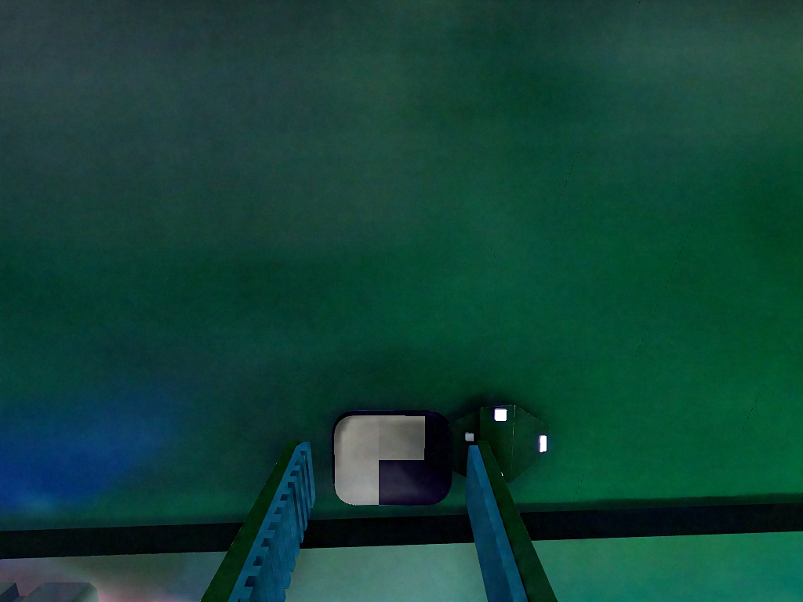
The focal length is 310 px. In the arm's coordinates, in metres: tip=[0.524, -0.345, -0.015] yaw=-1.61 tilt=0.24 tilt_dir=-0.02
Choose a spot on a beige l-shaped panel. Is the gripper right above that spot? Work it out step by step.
Beige l-shaped panel: pixel (380, 470)
Where the gripper would land: (389, 460)
Error right in the picture ~ -0.003 m
Error up in the picture ~ -0.004 m
Picture right, in the arm's axes = (cos(yaw), sin(yaw)) = (cos(-1.61), sin(-1.61)) = (-0.039, -0.999)
Picture up, in the arm's axes = (-sin(yaw), cos(yaw)) = (0.999, -0.039)
Move = error right * picture right + error up * picture up = -0.003 * (-0.039, -0.999) + (-0.004) * (0.999, -0.039) = (-0.004, 0.003) m
New position = tip + move = (0.524, -0.345) + (-0.004, 0.003) = (0.520, -0.342) m
Distance to move = sqrt((-0.004)**2 + 0.003**2) = 0.005 m
Lined up (within 0.02 m)? 0.005 < 0.02, so yes
